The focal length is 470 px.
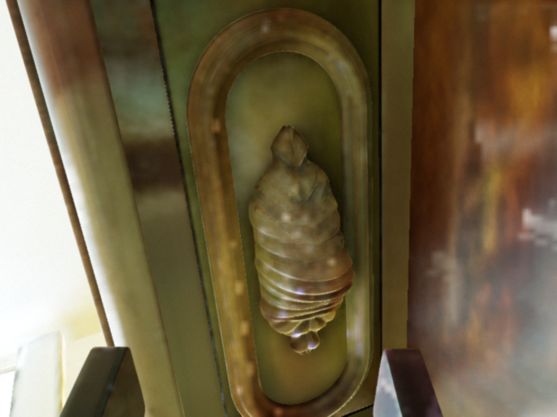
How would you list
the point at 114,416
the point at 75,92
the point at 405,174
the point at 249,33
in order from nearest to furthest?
the point at 114,416, the point at 75,92, the point at 249,33, the point at 405,174

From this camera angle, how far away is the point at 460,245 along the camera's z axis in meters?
0.163

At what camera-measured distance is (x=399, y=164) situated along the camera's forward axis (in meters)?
0.176

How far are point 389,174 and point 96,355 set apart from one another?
0.408 feet

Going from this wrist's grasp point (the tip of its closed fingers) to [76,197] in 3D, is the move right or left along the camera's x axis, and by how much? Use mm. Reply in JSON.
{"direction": "left", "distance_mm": 51}

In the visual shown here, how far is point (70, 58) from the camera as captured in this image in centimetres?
11.1

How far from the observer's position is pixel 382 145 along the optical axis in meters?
0.170

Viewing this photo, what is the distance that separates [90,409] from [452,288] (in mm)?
136

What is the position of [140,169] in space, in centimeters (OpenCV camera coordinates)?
(-4.1, -1.2, 13.9)

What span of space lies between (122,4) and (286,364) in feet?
0.463

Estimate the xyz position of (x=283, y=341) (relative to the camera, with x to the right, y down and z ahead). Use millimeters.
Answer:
(2, 52, 183)

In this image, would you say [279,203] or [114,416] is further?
[279,203]

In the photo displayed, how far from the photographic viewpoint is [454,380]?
18.5 cm

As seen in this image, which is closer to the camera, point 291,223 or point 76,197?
point 76,197

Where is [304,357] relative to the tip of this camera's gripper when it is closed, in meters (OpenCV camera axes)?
(0.015, 0.029, 0.095)

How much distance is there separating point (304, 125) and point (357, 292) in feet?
0.236

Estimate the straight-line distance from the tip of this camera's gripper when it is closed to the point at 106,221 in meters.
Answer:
0.061

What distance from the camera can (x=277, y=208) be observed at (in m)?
0.153

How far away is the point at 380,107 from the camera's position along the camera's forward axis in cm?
16.5

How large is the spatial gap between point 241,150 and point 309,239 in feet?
0.118

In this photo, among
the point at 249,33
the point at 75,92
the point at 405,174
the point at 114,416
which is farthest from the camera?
the point at 405,174

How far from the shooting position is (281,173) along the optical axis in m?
0.153

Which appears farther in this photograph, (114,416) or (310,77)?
(310,77)

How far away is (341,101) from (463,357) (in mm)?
106

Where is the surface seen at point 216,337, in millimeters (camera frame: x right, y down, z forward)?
(-23, 47, 171)

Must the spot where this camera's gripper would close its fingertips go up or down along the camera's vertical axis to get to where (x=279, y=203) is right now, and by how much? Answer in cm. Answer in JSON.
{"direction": "up", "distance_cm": 3.4}

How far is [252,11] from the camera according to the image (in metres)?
0.136
